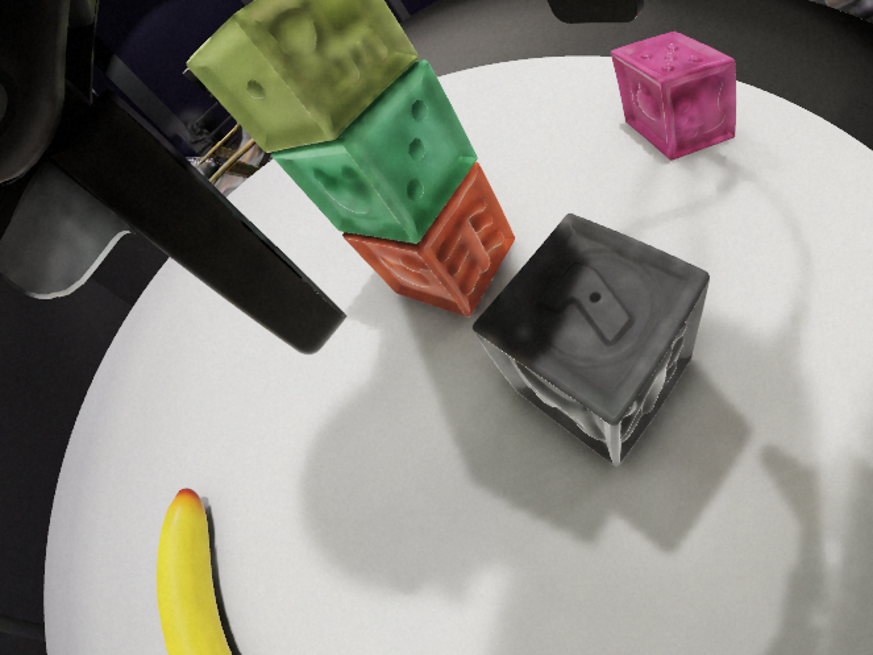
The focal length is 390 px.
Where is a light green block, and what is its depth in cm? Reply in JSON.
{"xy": [258, 69], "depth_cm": 9.8}
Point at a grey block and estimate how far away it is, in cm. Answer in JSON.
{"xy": [608, 367], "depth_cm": 9.6}
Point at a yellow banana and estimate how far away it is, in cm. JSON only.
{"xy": [196, 617], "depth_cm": 14.5}
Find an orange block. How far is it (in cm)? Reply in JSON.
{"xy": [458, 281], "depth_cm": 18.1}
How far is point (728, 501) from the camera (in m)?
0.10
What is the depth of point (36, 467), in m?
0.58
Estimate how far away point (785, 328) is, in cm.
11.1
